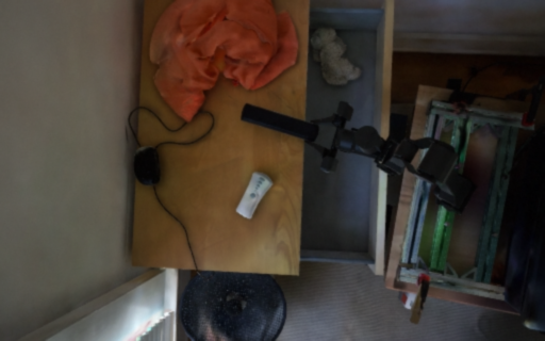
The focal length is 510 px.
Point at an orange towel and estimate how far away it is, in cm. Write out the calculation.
Location: (254, 59)
Endpoints: (154, 75), (276, 14)
Size in pixels = √((276 - 154)² + (75 - 14)²) = 136 px
Physical size ≈ 38.0 cm
Depth = focal length · physical size / size in pixels = 510 · 38.0 / 136 = 142.5 cm
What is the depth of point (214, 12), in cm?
136.9
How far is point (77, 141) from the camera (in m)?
1.15
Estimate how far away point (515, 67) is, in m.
2.14
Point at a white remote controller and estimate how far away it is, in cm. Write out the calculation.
Location: (247, 207)
Endpoints: (244, 216), (265, 174)
Size in pixels = √((265 - 244)² + (216 - 174)²) = 47 px
Physical size ≈ 12.8 cm
Depth = focal length · physical size / size in pixels = 510 · 12.8 / 47 = 138.9 cm
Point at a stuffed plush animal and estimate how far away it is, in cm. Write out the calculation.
Location: (325, 43)
Endpoints: (316, 30), (348, 82)
Size in pixels = √((348 - 316)² + (82 - 30)²) = 61 px
Physical size ≈ 19.1 cm
Depth = focal length · physical size / size in pixels = 510 · 19.1 / 61 = 159.7 cm
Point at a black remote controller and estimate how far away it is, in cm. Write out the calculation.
Location: (291, 126)
Endpoints: (241, 111), (318, 134)
Size in pixels = √((318 - 241)² + (134 - 111)²) = 80 px
Physical size ≈ 21.3 cm
Depth = focal length · physical size / size in pixels = 510 · 21.3 / 80 = 135.8 cm
